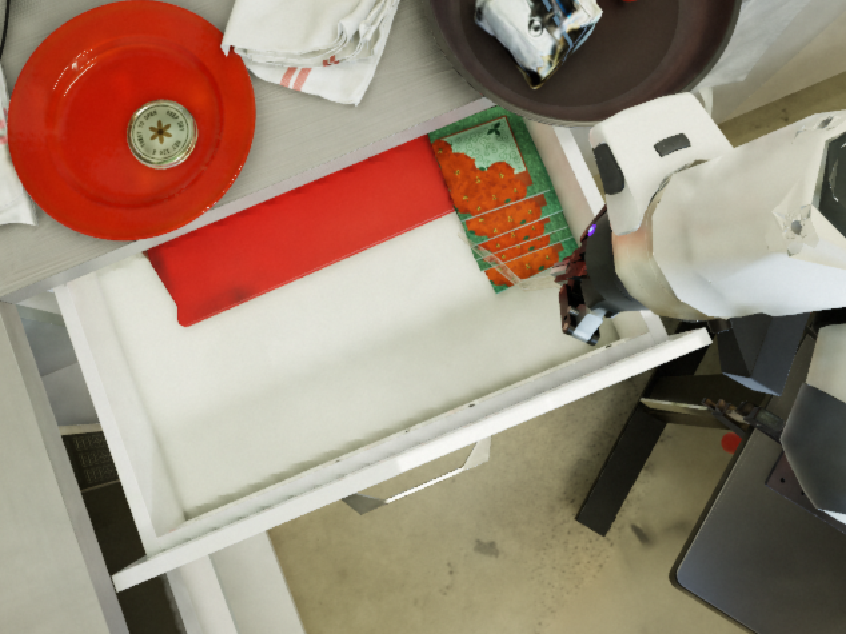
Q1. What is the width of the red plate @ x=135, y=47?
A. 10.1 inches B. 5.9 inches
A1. A.

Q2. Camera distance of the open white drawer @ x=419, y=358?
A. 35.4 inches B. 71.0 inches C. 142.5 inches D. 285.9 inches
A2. A.

